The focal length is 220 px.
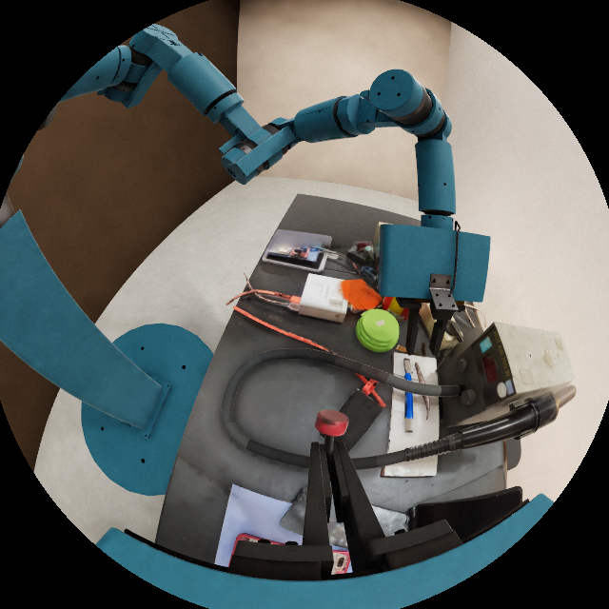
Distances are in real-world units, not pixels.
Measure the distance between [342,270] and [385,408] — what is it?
319 millimetres

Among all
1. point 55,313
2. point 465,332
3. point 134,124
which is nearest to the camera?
point 55,313

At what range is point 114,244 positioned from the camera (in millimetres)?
996

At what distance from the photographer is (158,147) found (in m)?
1.070

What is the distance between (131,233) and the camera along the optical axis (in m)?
1.126

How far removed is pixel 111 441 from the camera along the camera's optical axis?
14.39 inches

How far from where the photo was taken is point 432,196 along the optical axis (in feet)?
0.638

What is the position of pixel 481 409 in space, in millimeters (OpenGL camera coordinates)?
(237, -141, -204)

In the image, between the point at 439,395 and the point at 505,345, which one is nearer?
the point at 505,345

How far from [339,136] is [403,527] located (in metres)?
0.568

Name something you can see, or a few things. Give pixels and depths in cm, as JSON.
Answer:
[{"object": "white usb charger", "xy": [314, 297], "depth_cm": 40.7}, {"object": "flat rectangular electronics", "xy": [282, 245], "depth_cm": 52.9}, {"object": "hot air gun handle", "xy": [516, 418], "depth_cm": 13.9}, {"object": "red-capped rod", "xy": [337, 425], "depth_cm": 8.9}, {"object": "orange cloth scrap", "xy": [366, 298], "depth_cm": 40.9}, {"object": "light blue rectangular sheet", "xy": [256, 511], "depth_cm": 19.0}]

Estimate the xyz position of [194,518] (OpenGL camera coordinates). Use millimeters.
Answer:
(-151, -293, -171)

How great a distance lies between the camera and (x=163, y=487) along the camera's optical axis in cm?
32.6

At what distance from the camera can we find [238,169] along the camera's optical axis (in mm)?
315

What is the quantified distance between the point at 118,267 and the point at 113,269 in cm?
4.4

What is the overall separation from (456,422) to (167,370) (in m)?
0.702

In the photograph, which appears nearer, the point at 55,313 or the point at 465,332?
the point at 55,313

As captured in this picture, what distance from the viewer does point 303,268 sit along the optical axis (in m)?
0.498
